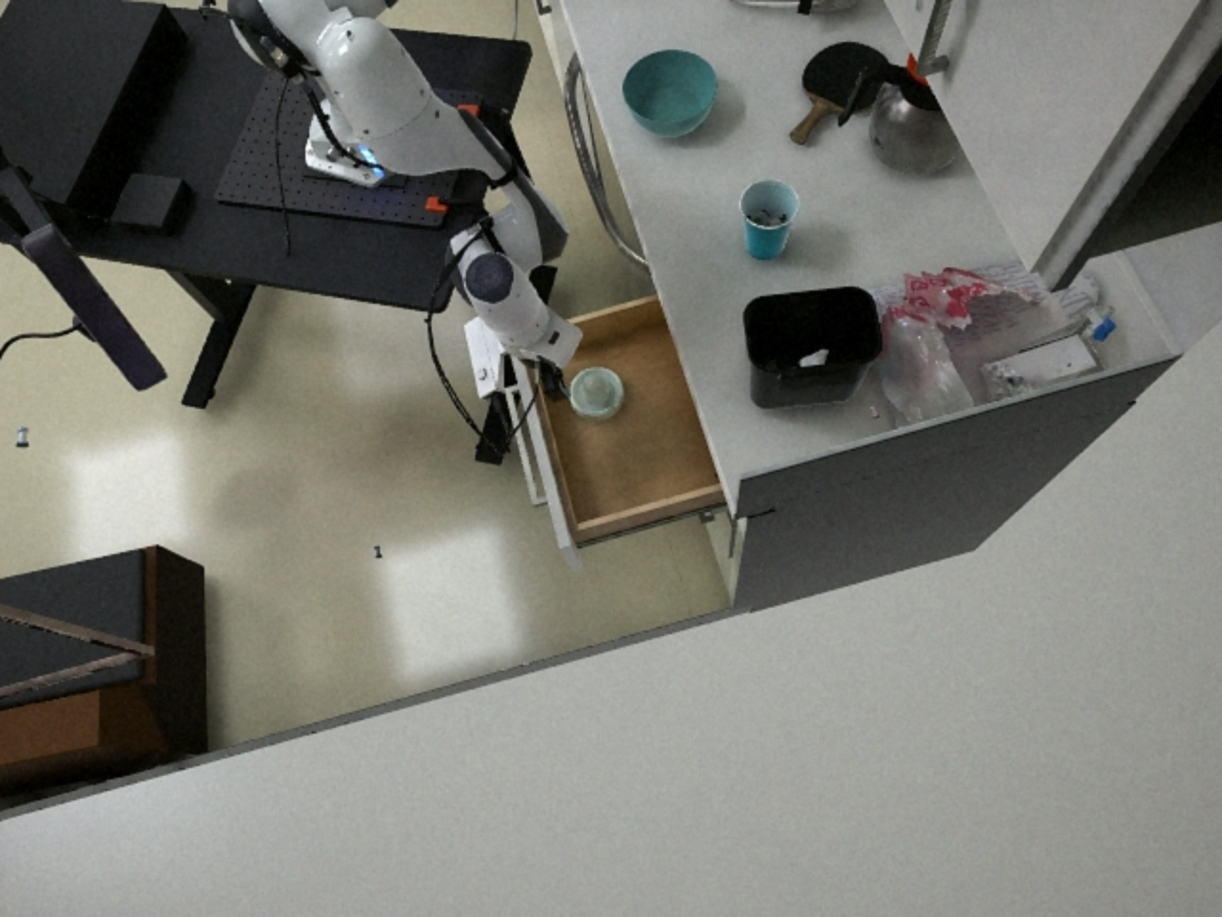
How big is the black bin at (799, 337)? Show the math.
True span ≈ 19.7 cm
Edges: (744, 355), (882, 340)
Span in the image = √((882 − 744)² + (355 − 340)²) = 139 px
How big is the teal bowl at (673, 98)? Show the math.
True span ≈ 17.0 cm
Edges: (622, 93), (715, 93)
Span in the image = 715 − 622 = 93 px
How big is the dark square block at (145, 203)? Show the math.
True span ≈ 12.2 cm
Edges: (118, 200), (184, 209)
Span in the image = √((184 − 118)² + (209 − 200)²) = 67 px
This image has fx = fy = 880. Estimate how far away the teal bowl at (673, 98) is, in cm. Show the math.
Depth = focal length × true span ÷ span in the image = 880 × 17.0 ÷ 93 = 160.9 cm
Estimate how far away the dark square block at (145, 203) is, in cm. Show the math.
Depth = focal length × true span ÷ span in the image = 880 × 12.2 ÷ 67 = 160.2 cm
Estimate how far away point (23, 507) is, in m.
2.498
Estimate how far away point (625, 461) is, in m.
1.586
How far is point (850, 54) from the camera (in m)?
1.636
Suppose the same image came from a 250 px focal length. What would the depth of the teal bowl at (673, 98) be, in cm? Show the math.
Depth = focal length × true span ÷ span in the image = 250 × 17.0 ÷ 93 = 45.7 cm
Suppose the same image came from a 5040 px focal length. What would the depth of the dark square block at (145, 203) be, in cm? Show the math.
Depth = focal length × true span ÷ span in the image = 5040 × 12.2 ÷ 67 = 917.7 cm
